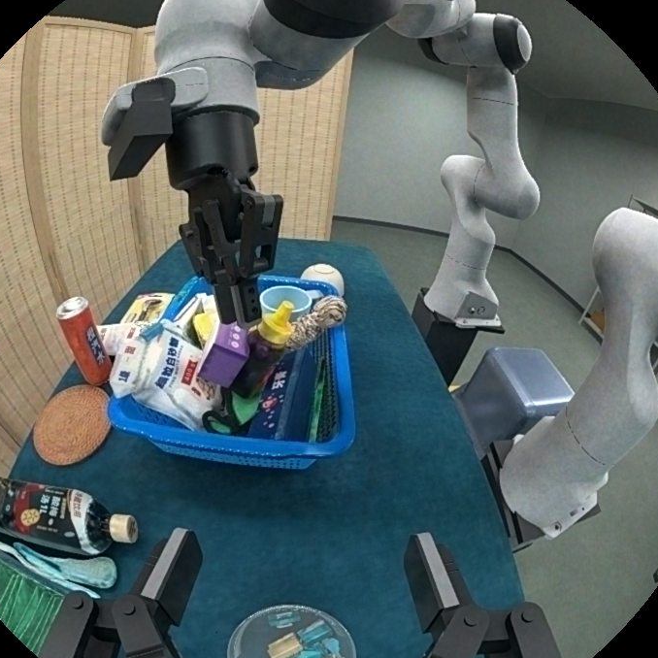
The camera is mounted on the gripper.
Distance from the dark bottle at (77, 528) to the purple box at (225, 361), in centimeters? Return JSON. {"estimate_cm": 25.8}
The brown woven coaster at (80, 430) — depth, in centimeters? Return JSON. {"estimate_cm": 29.4}
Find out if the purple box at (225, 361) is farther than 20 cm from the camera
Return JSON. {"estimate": true}
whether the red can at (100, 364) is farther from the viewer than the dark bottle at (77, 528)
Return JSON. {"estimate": true}
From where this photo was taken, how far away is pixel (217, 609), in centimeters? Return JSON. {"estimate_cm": 17.5}
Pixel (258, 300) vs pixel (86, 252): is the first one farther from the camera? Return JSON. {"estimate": false}
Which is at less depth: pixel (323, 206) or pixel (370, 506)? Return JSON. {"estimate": "pixel (370, 506)"}
